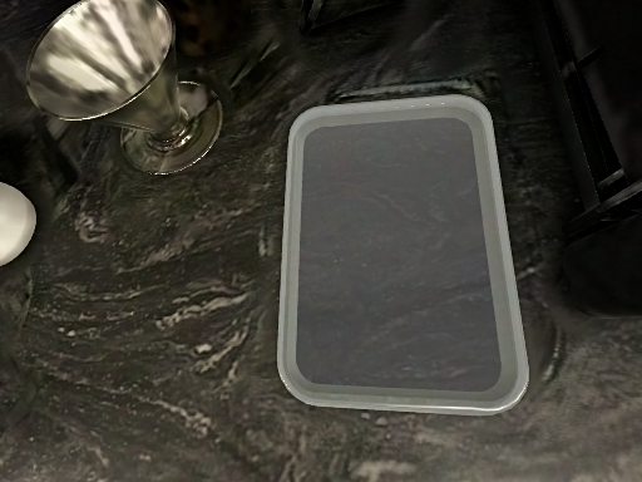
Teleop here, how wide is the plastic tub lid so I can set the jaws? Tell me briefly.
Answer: About 14.8 centimetres across.
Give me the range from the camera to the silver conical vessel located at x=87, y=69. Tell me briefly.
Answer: It's about 24.1 centimetres away.
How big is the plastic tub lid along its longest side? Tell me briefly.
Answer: 21.6 centimetres end to end.
